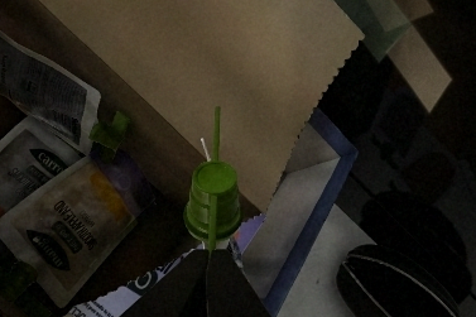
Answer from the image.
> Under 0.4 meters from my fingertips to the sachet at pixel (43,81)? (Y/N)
Y
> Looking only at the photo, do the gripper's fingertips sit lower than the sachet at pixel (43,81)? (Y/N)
Y
